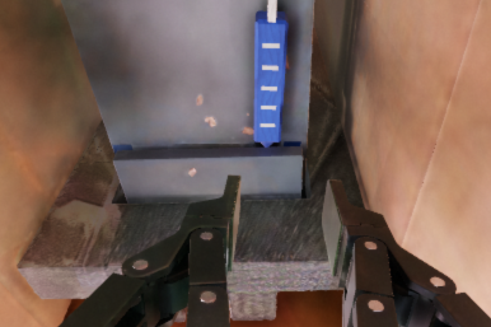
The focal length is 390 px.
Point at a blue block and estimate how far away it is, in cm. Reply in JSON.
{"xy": [267, 31], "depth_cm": 24.9}
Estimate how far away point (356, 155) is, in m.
0.369
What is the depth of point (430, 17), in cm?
19.8
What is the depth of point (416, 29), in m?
0.216
